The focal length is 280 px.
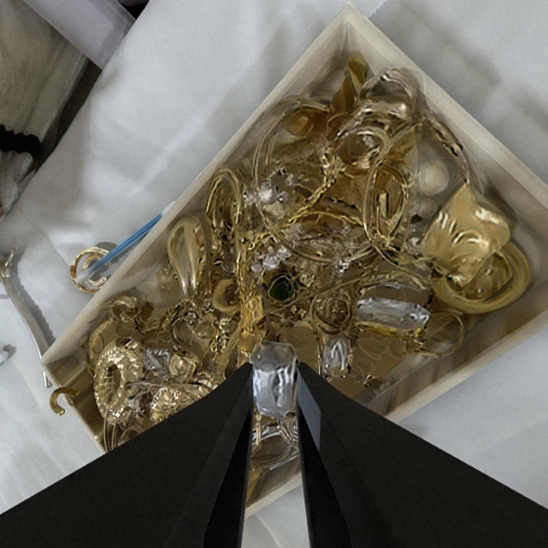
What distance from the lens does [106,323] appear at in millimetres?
152

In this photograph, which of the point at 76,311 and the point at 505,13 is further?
the point at 76,311

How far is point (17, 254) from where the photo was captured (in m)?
0.17

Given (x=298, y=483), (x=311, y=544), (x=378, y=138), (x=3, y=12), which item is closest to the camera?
(x=311, y=544)

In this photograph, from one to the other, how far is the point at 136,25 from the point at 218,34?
4.1 cm

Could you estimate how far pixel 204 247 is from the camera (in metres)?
0.12

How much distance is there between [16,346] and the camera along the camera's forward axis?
18.2 centimetres

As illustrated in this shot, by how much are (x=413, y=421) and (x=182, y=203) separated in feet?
0.45

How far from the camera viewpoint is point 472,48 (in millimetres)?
105

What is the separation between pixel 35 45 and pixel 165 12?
0.10m

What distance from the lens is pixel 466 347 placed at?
0.10 m

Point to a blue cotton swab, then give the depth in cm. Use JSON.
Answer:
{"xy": [148, 227], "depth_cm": 14.1}

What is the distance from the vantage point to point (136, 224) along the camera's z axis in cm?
14.9

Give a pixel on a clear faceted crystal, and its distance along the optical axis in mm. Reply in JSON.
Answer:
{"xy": [276, 396], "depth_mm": 90}

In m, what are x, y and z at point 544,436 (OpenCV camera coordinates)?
(0.104, 0.063, 0.110)

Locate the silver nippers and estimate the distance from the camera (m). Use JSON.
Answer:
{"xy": [40, 342], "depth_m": 0.169}

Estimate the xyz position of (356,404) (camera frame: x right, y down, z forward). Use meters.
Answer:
(0.017, 0.026, 0.057)

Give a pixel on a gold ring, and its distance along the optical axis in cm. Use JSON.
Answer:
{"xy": [78, 259], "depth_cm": 15.4}

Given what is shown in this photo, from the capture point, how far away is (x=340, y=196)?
10.8 centimetres

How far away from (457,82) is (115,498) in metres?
0.15

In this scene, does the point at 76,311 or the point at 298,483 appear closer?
the point at 298,483

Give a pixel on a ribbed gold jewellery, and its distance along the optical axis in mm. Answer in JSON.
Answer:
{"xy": [104, 385], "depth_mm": 146}
